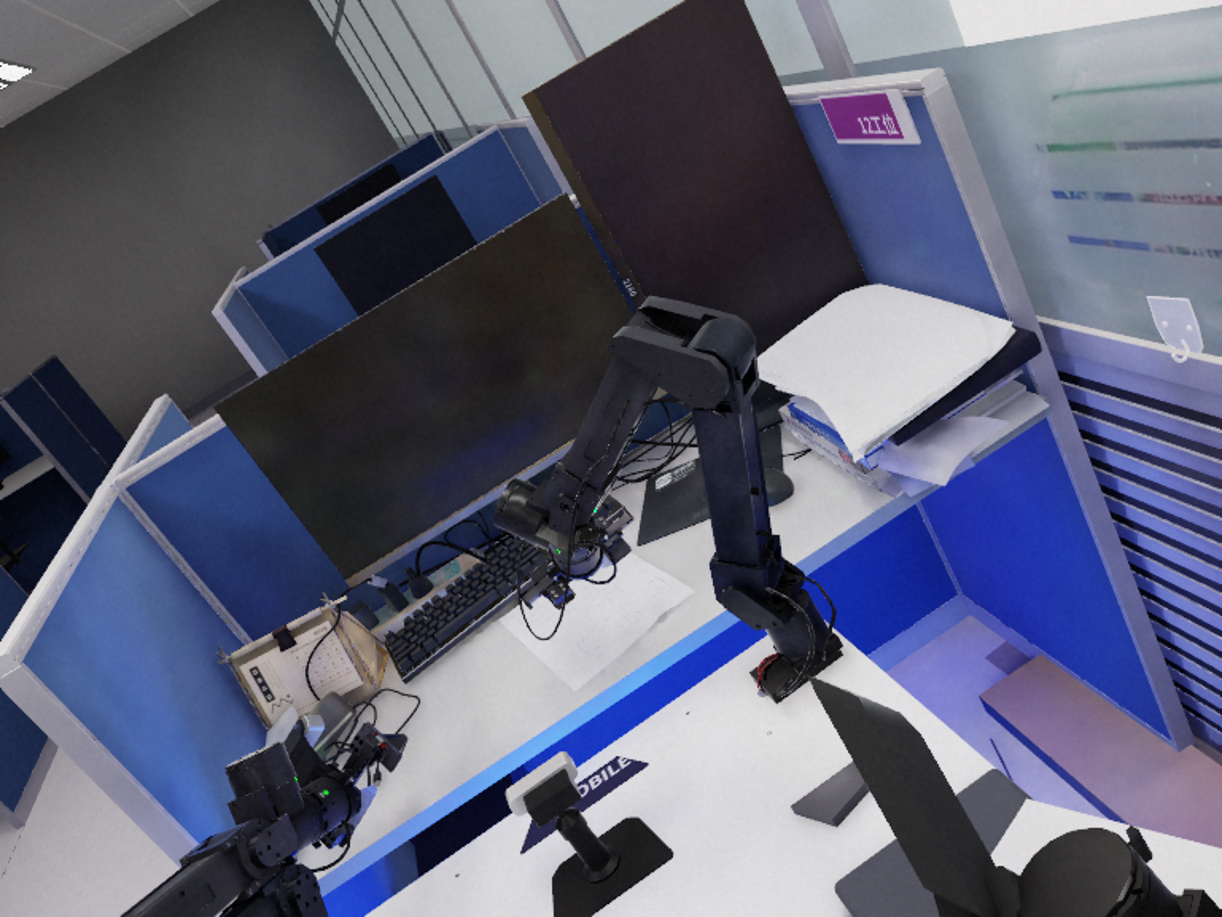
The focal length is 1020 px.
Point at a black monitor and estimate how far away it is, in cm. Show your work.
Location: (525, 325)
Opposite edges: (290, 507), (628, 302)
Apparent span = √((628 − 290)² + (507 − 302)²) = 395 px
Actual span ≈ 61.6 cm
Depth = focal length × actual span / apparent span = 1020 × 61.6 / 395 = 159.1 cm
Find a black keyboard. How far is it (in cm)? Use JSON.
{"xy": [420, 631], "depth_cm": 161.3}
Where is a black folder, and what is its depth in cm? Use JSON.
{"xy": [988, 373], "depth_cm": 126.3}
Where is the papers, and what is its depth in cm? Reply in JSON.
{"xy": [871, 382], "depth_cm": 135.5}
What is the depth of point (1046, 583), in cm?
171.0
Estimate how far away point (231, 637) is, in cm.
172.2
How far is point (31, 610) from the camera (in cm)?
119.5
